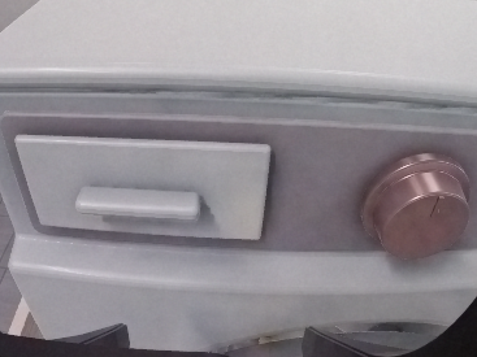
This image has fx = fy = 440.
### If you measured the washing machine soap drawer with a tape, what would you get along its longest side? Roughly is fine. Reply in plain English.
Maybe 10 centimetres.

